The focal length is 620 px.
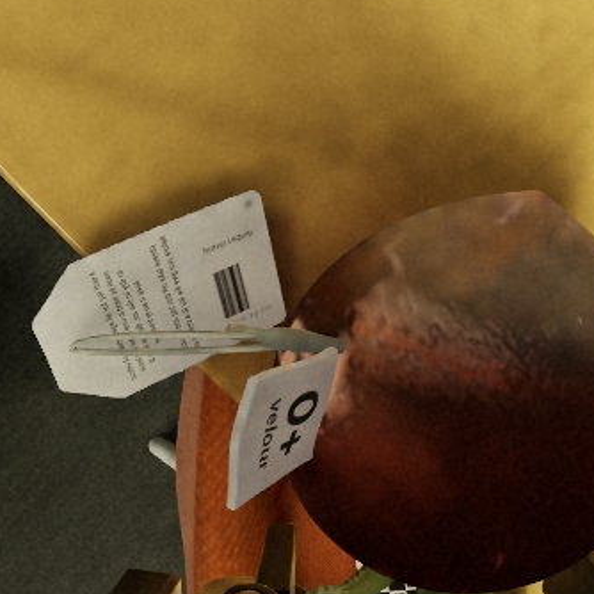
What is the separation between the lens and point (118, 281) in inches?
4.53

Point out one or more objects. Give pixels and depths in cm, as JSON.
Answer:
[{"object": "toy", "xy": [434, 360], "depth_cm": 8.6}]

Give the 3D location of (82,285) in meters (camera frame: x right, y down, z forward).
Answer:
(-0.040, -0.003, 0.112)

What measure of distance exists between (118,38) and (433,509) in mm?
106

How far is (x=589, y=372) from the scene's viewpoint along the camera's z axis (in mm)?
85

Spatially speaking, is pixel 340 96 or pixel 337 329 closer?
pixel 337 329

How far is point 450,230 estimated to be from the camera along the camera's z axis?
0.096 m

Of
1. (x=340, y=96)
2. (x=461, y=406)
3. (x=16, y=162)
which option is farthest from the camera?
(x=340, y=96)

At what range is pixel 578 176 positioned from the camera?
168 mm

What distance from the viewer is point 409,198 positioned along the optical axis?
14.8cm

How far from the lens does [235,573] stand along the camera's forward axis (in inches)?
10.00

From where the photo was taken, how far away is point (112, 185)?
0.399 feet

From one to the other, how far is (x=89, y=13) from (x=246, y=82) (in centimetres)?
3.7

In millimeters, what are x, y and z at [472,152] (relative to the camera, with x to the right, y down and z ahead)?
(44, -38, 152)

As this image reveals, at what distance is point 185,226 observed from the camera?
0.118 metres

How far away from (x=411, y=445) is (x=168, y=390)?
33.81 inches

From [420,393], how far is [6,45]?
102mm
